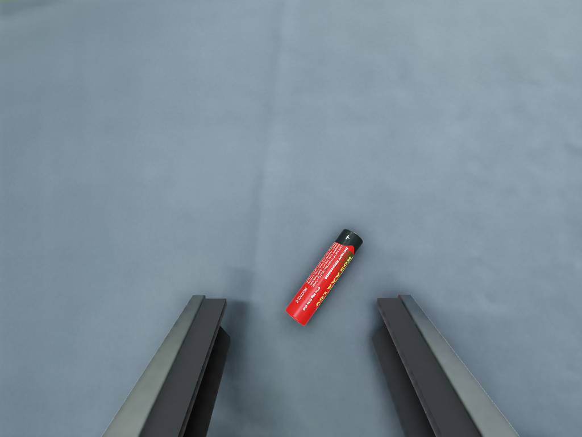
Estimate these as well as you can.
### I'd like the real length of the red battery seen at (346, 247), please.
43 mm

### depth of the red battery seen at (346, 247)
113 mm

